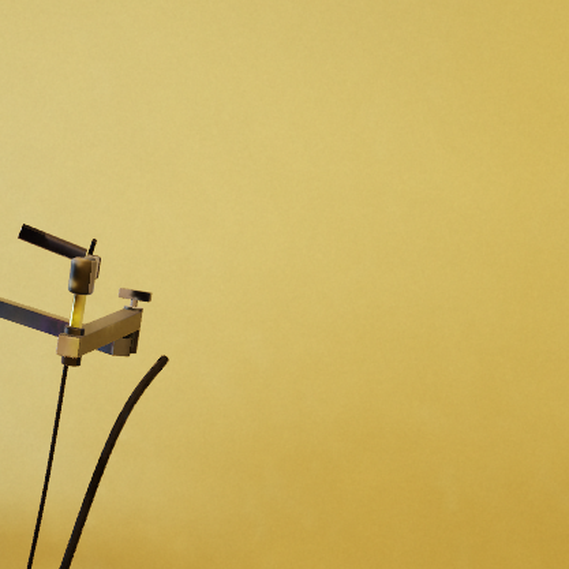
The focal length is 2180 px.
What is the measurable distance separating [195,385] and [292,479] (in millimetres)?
231

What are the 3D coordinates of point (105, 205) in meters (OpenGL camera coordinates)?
(-0.305, 0.135, -3.721)

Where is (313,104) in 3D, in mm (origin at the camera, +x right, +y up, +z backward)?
(48, 303, -3683)

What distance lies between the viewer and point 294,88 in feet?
12.09

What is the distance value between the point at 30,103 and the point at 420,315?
29.84 inches

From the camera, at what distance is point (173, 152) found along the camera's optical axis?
3707 millimetres

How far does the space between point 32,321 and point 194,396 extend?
1176 millimetres

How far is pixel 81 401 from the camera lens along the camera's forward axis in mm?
3743

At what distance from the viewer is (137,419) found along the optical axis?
3737 mm

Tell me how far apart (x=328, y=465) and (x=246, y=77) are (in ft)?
2.21

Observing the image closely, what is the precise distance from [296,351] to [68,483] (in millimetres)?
458

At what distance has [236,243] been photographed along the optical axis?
370.6 centimetres

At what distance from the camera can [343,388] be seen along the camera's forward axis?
12.153 feet

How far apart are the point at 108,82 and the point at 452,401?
31.36 inches

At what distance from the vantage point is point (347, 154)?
368.3cm

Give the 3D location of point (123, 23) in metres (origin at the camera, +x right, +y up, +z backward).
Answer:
(-0.273, 0.442, -3.702)

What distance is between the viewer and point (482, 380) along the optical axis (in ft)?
12.09

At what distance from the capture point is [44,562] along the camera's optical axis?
3.76 meters
